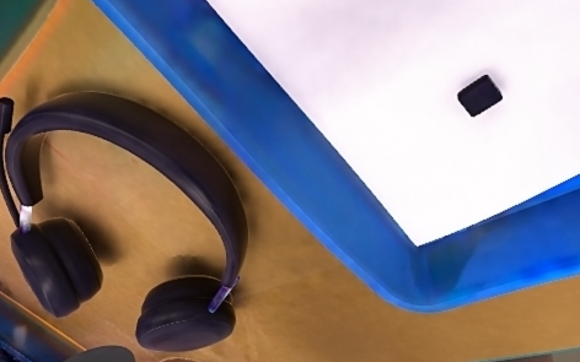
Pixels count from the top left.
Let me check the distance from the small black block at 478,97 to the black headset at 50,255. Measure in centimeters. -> The distance is about 27.7 centimetres.
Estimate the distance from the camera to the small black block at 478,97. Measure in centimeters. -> The depth is 13.9 centimetres.
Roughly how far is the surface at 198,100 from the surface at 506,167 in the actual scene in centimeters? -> I'd say 14.0 centimetres.
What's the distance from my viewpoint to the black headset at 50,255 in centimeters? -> I'd estimate 27.8 centimetres.
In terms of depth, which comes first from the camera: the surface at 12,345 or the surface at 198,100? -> Going with the surface at 198,100.
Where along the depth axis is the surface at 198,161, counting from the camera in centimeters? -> 21.0 centimetres.
